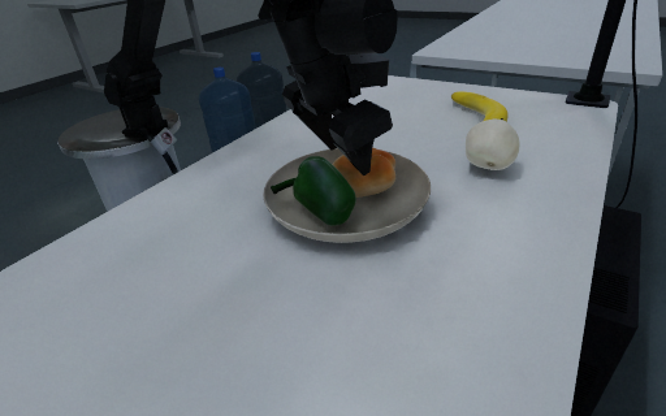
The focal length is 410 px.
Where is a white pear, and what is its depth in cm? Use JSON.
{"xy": [489, 147], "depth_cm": 56.7}
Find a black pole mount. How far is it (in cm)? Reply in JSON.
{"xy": [589, 96], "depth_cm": 79.7}
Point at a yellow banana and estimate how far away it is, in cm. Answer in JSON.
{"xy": [470, 102], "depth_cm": 80.2}
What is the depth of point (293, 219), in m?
0.535
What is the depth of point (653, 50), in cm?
107.8
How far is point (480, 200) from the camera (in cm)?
55.2
